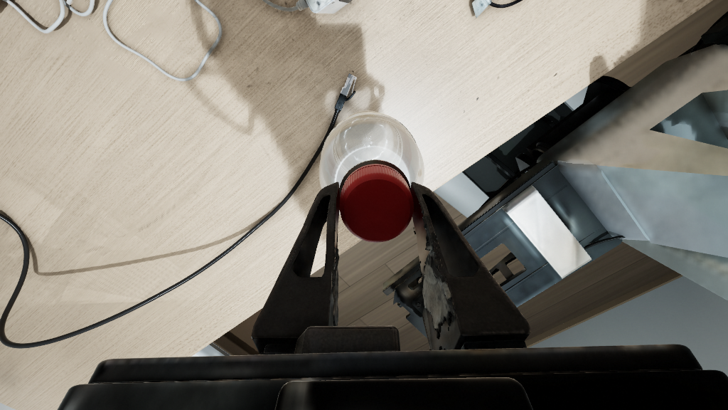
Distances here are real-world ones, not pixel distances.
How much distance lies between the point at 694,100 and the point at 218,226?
55.1 cm

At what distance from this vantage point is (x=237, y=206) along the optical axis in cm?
36.5

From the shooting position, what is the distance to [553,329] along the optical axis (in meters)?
1.534

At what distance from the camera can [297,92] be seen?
0.312 m

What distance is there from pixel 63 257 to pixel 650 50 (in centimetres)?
166.1

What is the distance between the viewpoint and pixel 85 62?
29.3cm

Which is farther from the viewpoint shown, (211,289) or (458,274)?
(211,289)

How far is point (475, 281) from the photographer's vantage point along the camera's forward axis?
7.4 centimetres

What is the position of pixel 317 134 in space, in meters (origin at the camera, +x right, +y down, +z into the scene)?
(-0.055, -0.083, 0.332)

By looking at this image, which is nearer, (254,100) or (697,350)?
(254,100)

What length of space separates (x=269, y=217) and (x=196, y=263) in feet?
0.445

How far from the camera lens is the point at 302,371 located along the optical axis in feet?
0.153

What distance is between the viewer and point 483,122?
0.334 meters

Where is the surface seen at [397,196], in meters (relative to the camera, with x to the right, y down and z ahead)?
(0.013, -0.003, 0.109)

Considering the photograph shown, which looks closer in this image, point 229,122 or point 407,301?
point 229,122

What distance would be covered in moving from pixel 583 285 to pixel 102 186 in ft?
6.035

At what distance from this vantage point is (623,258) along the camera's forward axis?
4.481 feet

